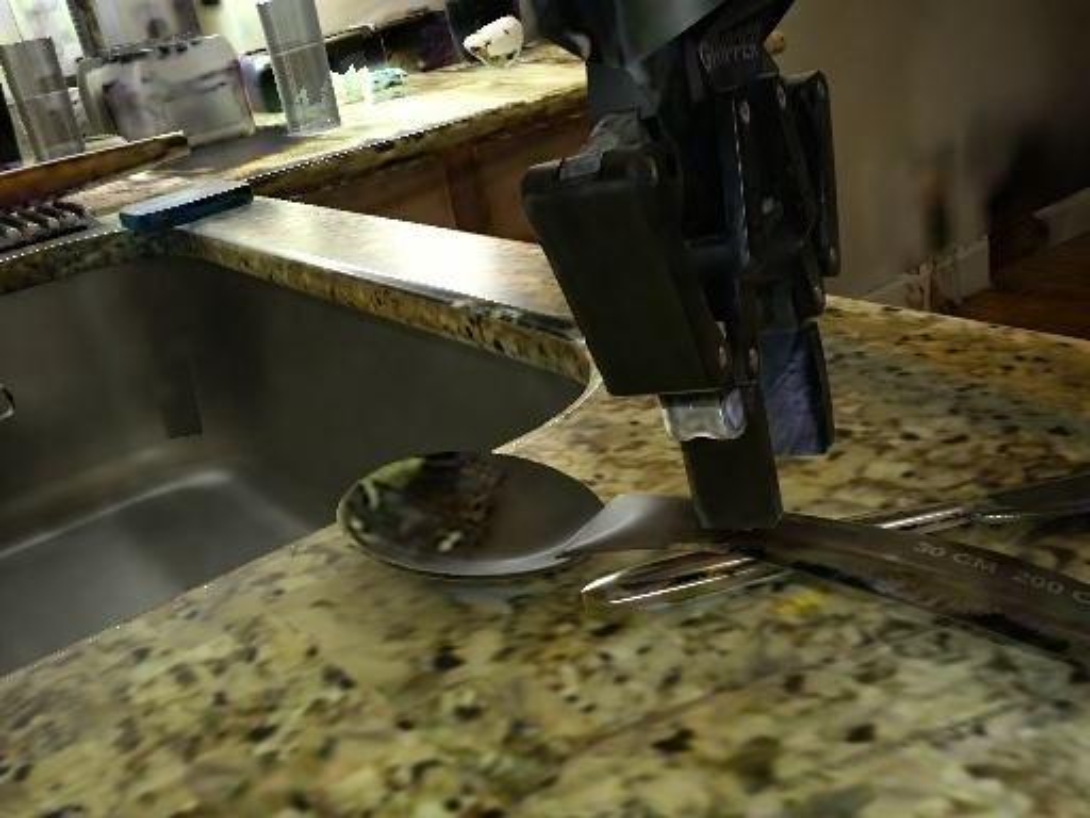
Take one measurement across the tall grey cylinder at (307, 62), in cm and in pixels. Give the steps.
Actual size ≈ 7.1 cm
Endpoints: (272, 71), (327, 58)
Size in the image = sqrt((327 - 272)^2 + (71 - 58)^2) = 57 px
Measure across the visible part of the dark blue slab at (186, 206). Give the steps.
Actual size ≈ 12.4 cm
Endpoints: (121, 224), (252, 189)
Size in the image = sqrt((252 - 121)^2 + (224 - 189)^2) = 136 px
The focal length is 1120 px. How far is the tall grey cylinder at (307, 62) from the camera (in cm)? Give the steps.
Distance from the camera = focal length * actual size / size in the image = 1120 * 7.1 / 57 = 139.5 cm
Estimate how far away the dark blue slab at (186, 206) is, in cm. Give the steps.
Distance from the camera = focal length * actual size / size in the image = 1120 * 12.4 / 136 = 102.1 cm
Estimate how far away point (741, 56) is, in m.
0.276
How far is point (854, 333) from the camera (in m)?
0.484
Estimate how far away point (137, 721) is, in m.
0.310
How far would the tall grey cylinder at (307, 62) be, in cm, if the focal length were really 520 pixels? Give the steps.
Distance from the camera = focal length * actual size / size in the image = 520 * 7.1 / 57 = 64.8 cm
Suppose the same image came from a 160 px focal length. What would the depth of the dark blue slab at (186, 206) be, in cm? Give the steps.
Distance from the camera = focal length * actual size / size in the image = 160 * 12.4 / 136 = 14.6 cm
